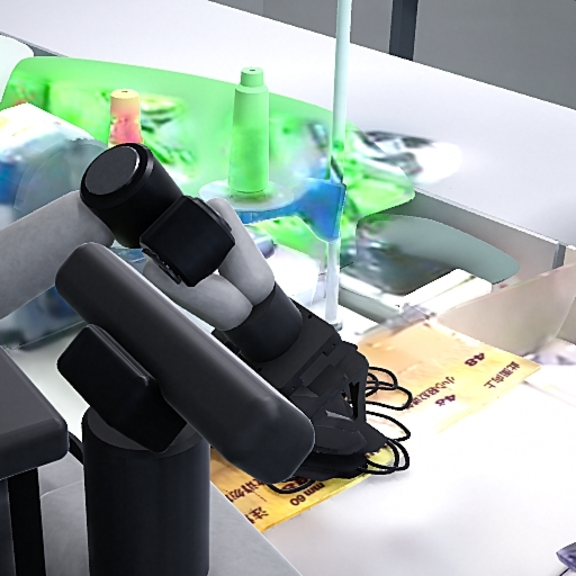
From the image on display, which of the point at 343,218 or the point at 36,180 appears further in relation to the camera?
the point at 343,218

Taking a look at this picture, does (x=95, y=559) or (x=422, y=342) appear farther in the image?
(x=422, y=342)

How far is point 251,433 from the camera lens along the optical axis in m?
0.481

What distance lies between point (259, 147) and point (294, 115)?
753 millimetres

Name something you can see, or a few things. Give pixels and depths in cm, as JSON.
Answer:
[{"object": "green thread cone", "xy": [246, 161], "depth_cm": 133.9}, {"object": "thread stand", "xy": [323, 222], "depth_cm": 143.1}]

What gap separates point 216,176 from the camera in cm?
181.9

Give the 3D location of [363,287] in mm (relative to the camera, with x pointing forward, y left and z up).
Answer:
(1641, -103, 1)

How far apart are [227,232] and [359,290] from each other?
30.15 inches

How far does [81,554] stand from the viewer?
2.017 ft

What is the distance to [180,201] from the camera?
0.890 meters

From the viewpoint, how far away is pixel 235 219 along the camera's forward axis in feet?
2.956

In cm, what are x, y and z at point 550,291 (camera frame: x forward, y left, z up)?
(168.9, -36.7, -0.6)

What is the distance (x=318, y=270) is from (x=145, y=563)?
1080 millimetres

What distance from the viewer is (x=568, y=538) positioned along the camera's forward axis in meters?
1.169

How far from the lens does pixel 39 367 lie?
1417 millimetres

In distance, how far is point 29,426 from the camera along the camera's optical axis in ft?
1.520

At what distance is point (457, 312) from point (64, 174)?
1.760ft

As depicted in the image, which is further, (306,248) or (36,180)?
(306,248)
